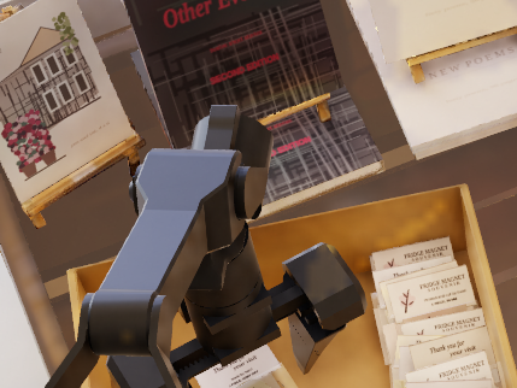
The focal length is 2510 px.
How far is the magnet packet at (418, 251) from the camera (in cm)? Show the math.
Real span ≈ 6.2 cm
Endpoints: (372, 258), (451, 247)
Span in the image = sqrt((451 - 372)^2 + (258 - 247)^2) = 80 px
Depth = focal length * real span / span in the image = 2510 * 6.2 / 80 = 194.5 cm
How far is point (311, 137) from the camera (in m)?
2.017
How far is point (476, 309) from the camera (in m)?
1.889
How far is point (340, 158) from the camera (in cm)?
200.1
